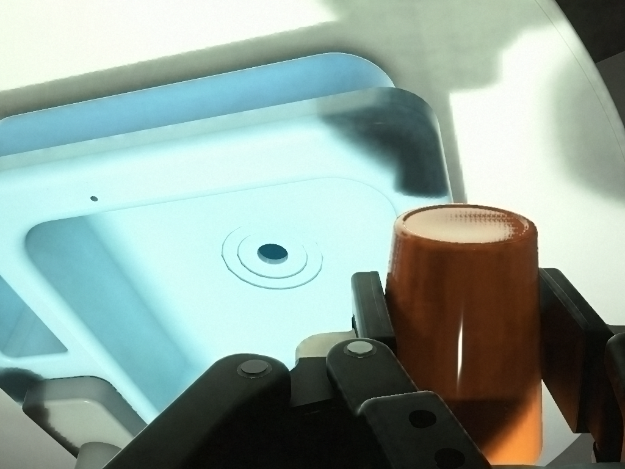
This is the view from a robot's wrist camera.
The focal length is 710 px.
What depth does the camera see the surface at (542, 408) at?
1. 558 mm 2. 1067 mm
1.
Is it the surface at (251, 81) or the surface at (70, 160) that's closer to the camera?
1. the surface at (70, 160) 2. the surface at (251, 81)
1.
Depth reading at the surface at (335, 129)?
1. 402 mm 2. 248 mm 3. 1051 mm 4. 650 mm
2.
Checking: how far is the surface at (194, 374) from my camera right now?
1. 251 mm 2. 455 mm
2.
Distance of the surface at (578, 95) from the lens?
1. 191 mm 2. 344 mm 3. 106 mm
2.
